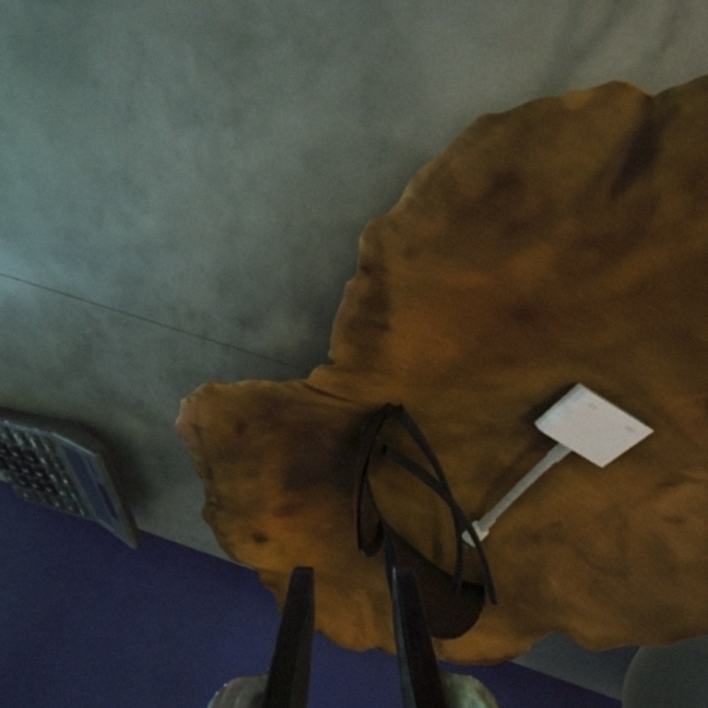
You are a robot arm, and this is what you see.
Prompt: Camera-to-gray calculator at pixel [55, 481] range in inches?
Response: 8.8 inches

Prompt: Which is the more faraway one, the white adapter at pixel [598, 420] or the dark sunglasses at pixel [440, 598]?
Response: The dark sunglasses

Prompt: depth of point [690, 440]
Measure in inches.
Response: 4.8 inches

Prompt: I'd like to know which is nearer the camera: point [218, 494] or point [508, 83].
Response: Point [508, 83]

